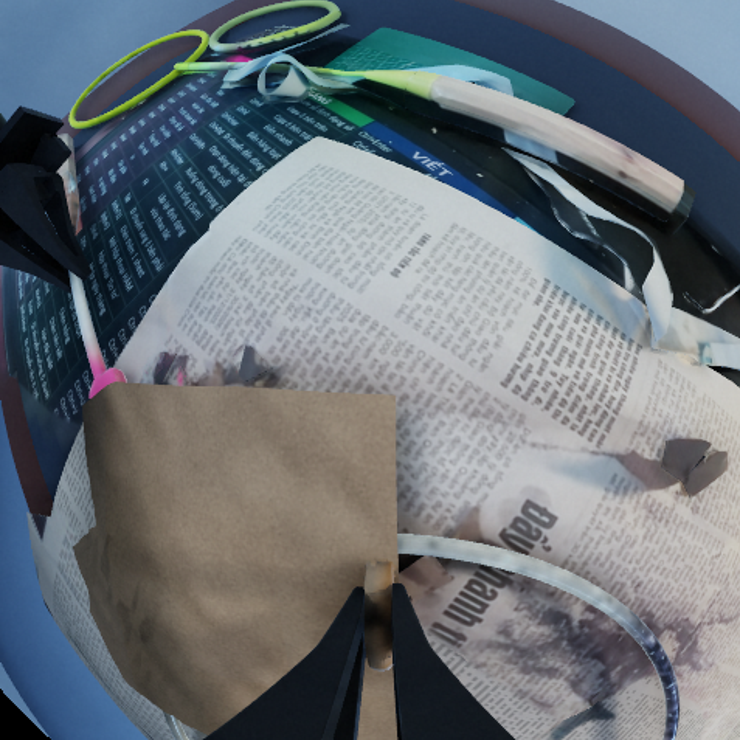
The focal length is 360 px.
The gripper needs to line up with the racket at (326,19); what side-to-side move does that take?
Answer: 6.6 cm to the left
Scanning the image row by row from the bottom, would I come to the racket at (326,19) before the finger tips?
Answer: no
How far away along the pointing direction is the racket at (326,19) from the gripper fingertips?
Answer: about 24.4 cm
